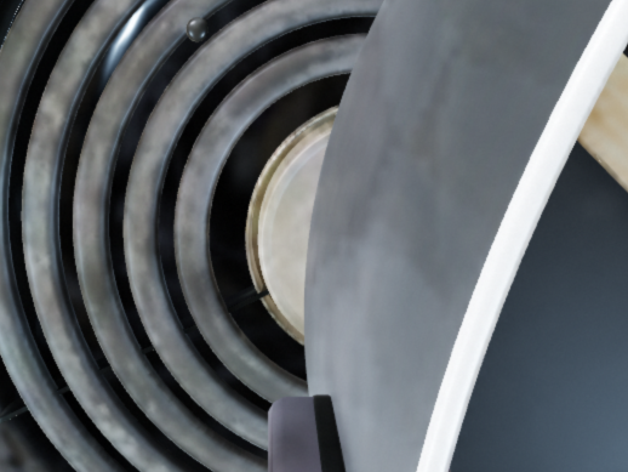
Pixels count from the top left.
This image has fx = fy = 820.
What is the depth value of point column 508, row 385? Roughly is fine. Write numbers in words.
fourteen centimetres
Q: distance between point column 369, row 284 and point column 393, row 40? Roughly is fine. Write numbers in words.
four centimetres
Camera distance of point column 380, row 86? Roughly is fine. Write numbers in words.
nine centimetres
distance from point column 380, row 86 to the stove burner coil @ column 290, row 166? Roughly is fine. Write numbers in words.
nine centimetres
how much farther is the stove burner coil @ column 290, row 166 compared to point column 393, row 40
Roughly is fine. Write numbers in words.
nine centimetres
